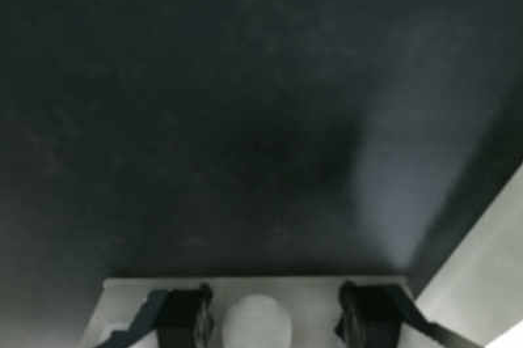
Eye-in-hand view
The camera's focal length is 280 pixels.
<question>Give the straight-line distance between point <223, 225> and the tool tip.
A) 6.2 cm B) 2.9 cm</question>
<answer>B</answer>
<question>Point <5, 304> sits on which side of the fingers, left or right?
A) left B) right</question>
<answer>A</answer>
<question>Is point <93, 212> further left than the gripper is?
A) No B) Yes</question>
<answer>B</answer>
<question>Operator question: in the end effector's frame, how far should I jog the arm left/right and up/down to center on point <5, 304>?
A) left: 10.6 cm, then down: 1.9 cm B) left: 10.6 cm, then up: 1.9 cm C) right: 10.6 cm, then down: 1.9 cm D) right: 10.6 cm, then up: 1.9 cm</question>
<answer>A</answer>
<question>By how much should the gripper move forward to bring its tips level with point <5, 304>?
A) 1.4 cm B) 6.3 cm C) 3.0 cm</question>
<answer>C</answer>
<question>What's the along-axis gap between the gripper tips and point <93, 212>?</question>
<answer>0.9 cm</answer>
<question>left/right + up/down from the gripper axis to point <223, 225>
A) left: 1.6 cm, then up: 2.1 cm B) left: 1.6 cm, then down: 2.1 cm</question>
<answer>A</answer>
